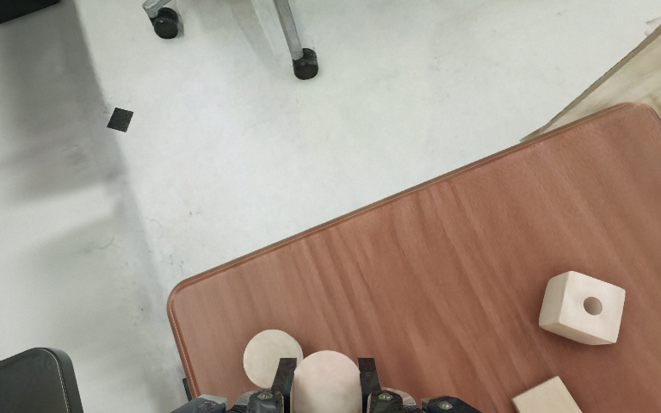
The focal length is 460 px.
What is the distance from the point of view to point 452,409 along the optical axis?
14.5cm

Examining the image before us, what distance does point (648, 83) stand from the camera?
13.09 inches

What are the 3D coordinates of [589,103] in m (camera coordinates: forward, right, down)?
(0.373, 0.209, -0.083)

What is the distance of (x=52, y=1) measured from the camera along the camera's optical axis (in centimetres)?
125.4

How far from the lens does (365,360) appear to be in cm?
19.3

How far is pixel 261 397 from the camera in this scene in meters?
0.154

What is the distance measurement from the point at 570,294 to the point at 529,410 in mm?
66

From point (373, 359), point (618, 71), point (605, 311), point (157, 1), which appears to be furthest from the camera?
point (157, 1)

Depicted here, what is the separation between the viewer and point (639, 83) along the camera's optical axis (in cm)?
33.7

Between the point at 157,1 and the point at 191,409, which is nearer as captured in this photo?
the point at 191,409

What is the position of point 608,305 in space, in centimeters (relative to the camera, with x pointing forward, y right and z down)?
(24.1, 14.6, 5.2)

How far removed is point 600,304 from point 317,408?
16.3 centimetres

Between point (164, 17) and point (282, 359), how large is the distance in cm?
118.9

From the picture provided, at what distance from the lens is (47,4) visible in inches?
49.46

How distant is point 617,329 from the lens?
23.7 cm

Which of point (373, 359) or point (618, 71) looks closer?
point (373, 359)

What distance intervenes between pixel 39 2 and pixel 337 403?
4.791 ft
